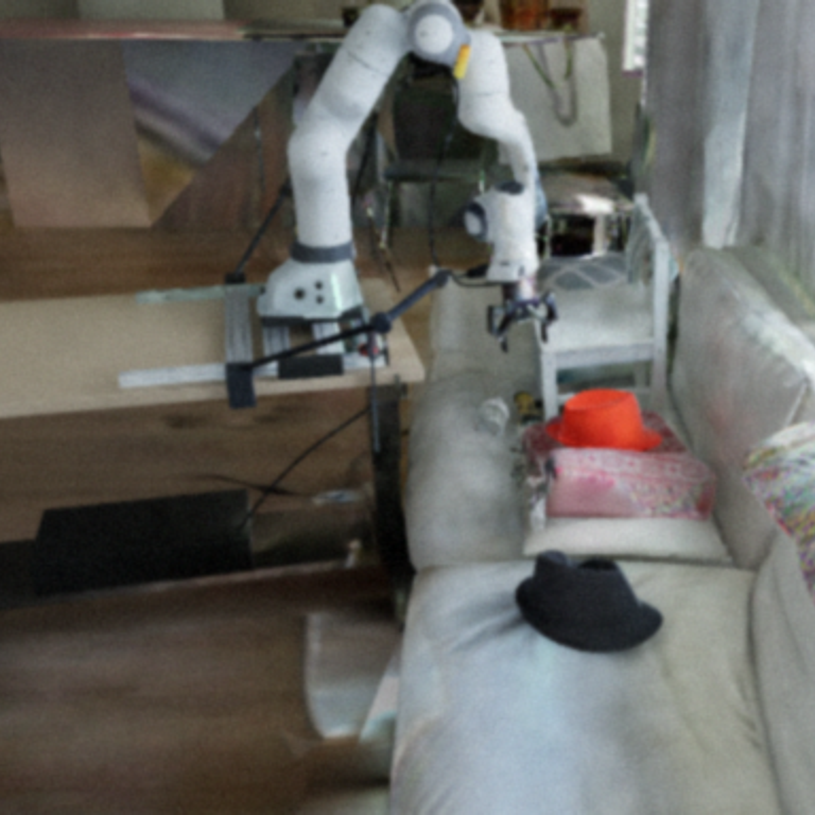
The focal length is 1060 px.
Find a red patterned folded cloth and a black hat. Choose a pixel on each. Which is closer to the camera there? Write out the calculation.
Red patterned folded cloth: pixel (678, 493), depth ≈ 211.7 cm
Black hat: pixel (574, 603), depth ≈ 183.8 cm
Comparison: 183.8 < 211.7
Closer: black hat
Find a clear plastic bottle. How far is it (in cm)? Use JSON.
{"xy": [495, 417], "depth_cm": 249.2}
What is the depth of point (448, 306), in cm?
289.1
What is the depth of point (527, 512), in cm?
216.9
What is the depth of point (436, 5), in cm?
195.6
